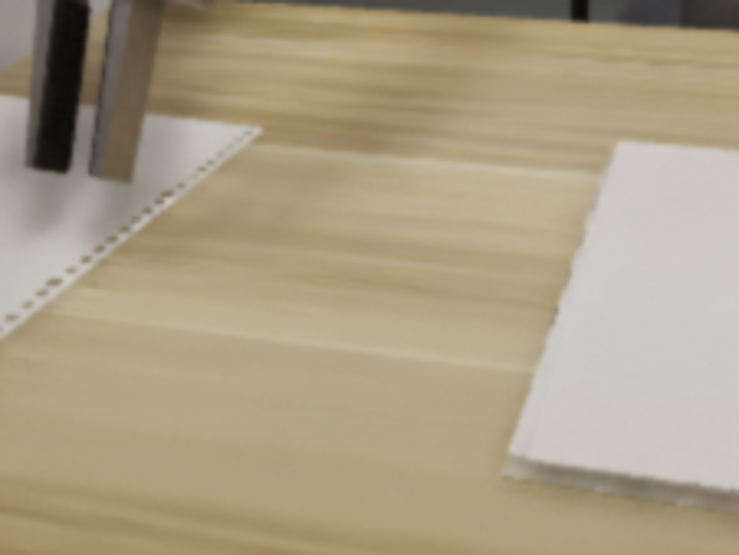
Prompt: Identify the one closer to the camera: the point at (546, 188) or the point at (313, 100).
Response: The point at (546, 188).

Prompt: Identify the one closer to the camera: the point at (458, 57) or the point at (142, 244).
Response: The point at (142, 244).

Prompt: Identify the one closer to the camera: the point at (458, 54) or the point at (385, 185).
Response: The point at (385, 185).

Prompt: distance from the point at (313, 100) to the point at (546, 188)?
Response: Approximately 17.7 centimeters.

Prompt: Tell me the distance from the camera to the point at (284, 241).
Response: Approximately 46.1 centimeters.

